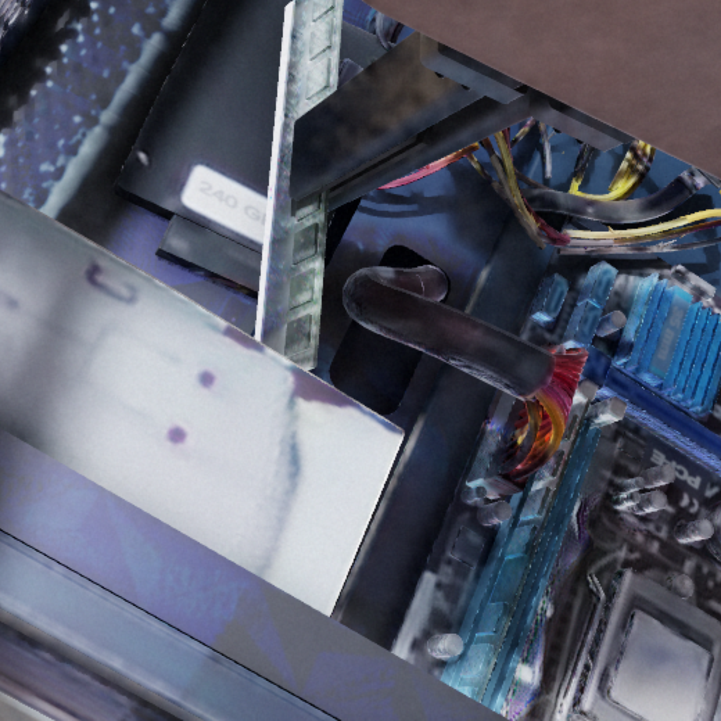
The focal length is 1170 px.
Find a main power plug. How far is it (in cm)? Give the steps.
Location: (537, 424)
Edge pixels: (508, 494), (566, 349)
Apparent span = sqrt((566 - 508)^2 + (494 - 349)^2) = 156 px
True span: about 5.0 cm
Depth = focal length * true span / apparent span = 1170 * 5.0 / 156 = 37.5 cm
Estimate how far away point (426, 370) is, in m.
0.405
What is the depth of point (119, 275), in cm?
20.8
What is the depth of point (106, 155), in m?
0.380
